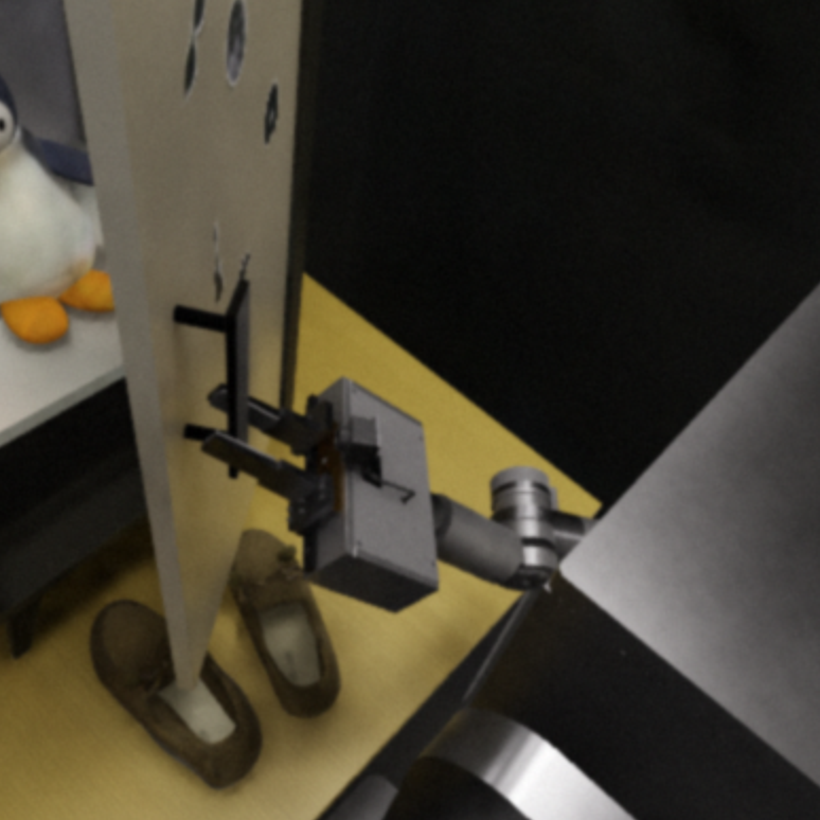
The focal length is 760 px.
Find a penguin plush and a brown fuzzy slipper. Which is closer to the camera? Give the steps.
Penguin plush: at (24, 225), depth ≈ 60.6 cm
Brown fuzzy slipper: at (126, 628), depth ≈ 80.5 cm
Compare the depths: 60.6 < 80.5
Closer: penguin plush
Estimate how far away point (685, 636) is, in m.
0.166
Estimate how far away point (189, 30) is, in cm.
33.8
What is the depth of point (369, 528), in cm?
49.2
